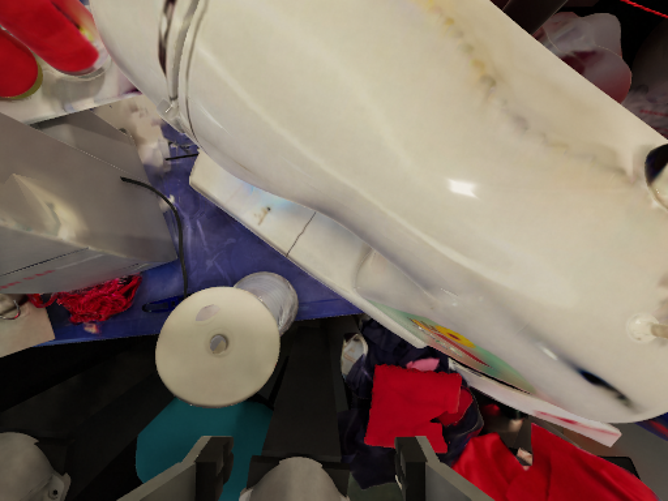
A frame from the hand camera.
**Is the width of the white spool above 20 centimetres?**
no

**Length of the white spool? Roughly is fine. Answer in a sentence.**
My estimate is 20 centimetres.

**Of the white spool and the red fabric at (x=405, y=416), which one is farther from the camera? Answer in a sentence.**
The more distant is the red fabric.

